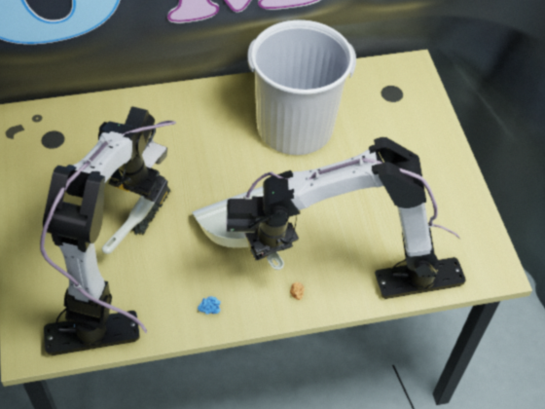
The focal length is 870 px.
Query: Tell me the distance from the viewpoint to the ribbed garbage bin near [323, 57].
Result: 2.16 m
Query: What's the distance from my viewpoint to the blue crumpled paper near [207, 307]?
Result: 1.90 m
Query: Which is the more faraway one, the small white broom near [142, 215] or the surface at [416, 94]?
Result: the surface at [416, 94]
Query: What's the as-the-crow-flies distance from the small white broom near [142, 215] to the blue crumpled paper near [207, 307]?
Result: 0.27 m
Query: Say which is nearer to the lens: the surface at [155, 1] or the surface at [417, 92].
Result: the surface at [155, 1]
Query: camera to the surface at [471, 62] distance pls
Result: 2.45 m
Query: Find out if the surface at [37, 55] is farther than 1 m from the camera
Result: yes
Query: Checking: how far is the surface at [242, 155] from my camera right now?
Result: 2.18 m
